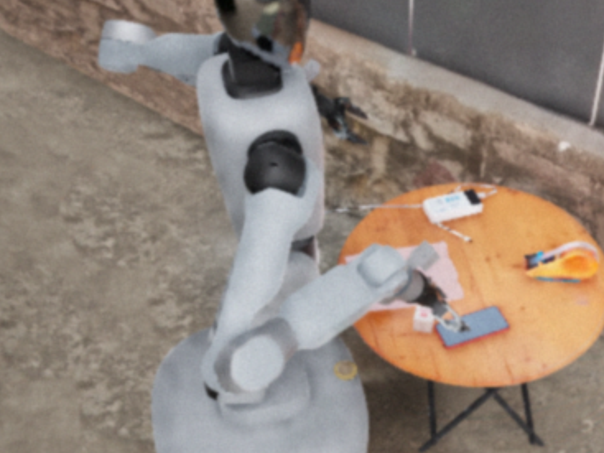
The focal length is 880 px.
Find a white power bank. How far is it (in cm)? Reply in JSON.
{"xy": [473, 200], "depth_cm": 234.6}
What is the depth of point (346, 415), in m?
2.247
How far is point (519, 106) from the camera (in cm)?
259.3
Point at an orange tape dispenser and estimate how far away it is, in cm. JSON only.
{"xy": [562, 269], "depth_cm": 213.7}
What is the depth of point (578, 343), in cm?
202.2
